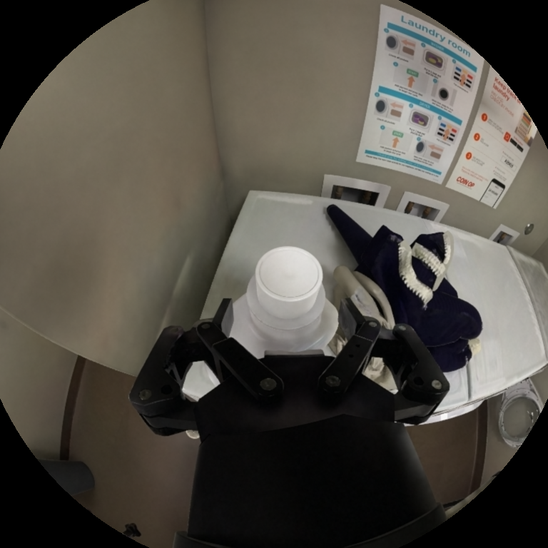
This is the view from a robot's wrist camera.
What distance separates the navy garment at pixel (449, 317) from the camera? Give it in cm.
28.7
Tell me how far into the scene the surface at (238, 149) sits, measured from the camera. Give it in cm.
65.2
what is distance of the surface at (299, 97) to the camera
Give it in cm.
47.7
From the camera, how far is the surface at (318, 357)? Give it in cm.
9.4
